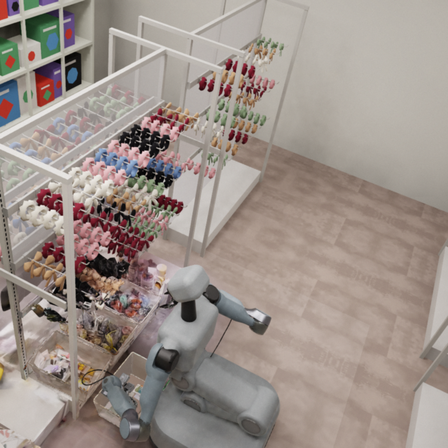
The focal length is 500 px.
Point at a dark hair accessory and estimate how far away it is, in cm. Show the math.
Location: (54, 315)
Edge pixels: (32, 307), (66, 320)
Size in pixels = √((66 - 32)² + (320 - 307)²) = 36 px
True size ≈ 17.5 cm
Distance from the camera = focal length · true size / size in pixels = 500 · 17.5 / 36 = 243.1 cm
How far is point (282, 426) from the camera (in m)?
2.856
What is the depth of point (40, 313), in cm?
236.4
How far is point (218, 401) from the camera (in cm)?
245.1
